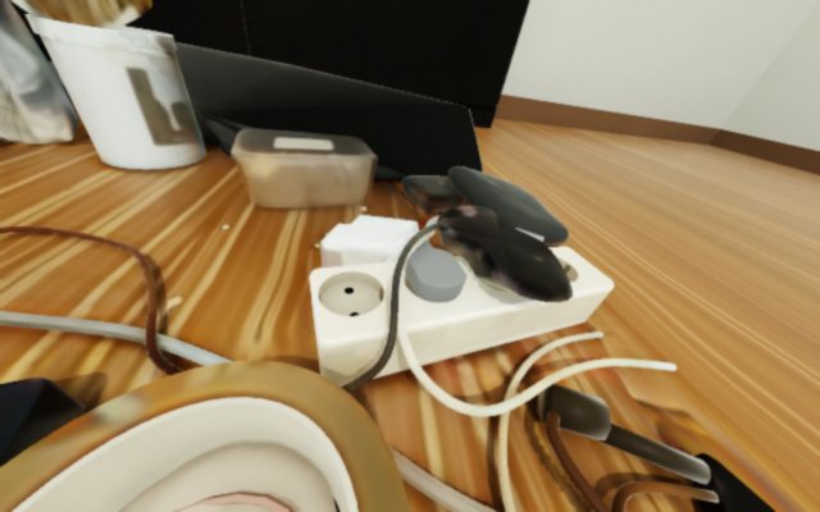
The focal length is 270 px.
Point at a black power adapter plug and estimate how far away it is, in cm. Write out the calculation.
Position in the image: (484, 246)
Opposite edges: (439, 215), (570, 298)
Size in pixels = sqrt((570 - 439)^2 + (298 - 215)^2) = 155 px
Physical size: about 8.7 cm
Depth = focal length * physical size / size in pixels = 270 * 8.7 / 155 = 15.2 cm
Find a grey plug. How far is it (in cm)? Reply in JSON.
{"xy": [429, 273], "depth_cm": 14.3}
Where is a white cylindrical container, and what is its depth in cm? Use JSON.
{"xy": [144, 71], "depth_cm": 26.1}
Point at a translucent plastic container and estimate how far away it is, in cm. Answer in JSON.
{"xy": [278, 161], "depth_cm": 24.3}
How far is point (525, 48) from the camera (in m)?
0.898
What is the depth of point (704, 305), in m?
0.245
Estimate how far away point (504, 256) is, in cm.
14.9
